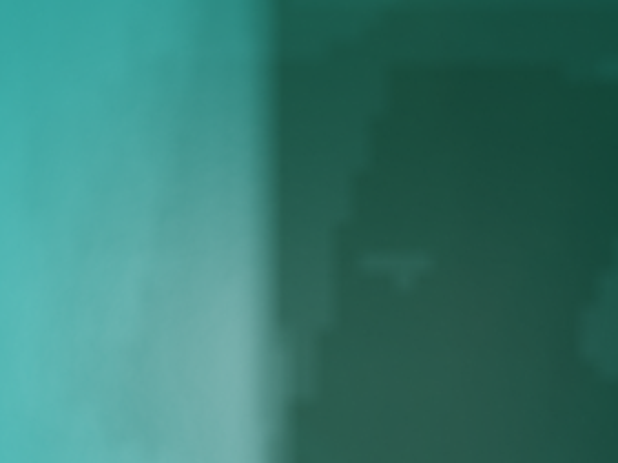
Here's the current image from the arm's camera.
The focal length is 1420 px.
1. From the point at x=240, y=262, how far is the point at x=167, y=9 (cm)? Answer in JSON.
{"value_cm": 3.2}
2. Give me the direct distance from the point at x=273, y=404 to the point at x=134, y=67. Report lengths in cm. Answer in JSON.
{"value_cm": 4.5}
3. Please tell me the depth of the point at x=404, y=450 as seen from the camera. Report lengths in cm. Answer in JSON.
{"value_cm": 17.9}
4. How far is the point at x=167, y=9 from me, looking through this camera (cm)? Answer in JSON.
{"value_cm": 17.0}
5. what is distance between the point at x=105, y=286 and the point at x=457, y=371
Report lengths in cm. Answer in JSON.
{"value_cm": 4.5}
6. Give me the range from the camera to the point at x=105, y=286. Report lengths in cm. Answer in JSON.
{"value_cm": 17.9}
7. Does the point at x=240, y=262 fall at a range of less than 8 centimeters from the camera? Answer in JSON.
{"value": false}
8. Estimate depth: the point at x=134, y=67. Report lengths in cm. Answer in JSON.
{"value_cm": 17.2}
